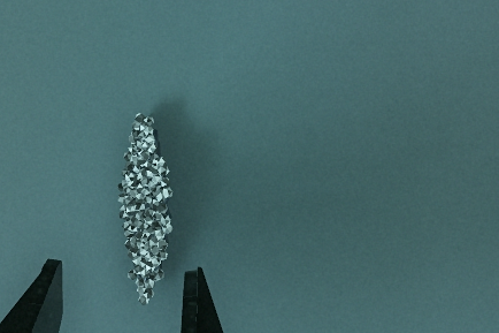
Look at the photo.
point 153,144 from gripper fingertips: 3.0 cm
the silver rhinestone hair pin lateral position vs fingertips: Right by 0.2 cm
vertical error from the gripper axis to point 145,287, wrist view: Down by 1.0 cm
the silver rhinestone hair pin ahead of fingertips along the gripper's axis: 1.3 cm
point 145,287 depth: 12.8 cm
point 145,287 lateral offset from the gripper axis: Right by 0.3 cm
side shift to align with point 145,248: Right by 0.3 cm
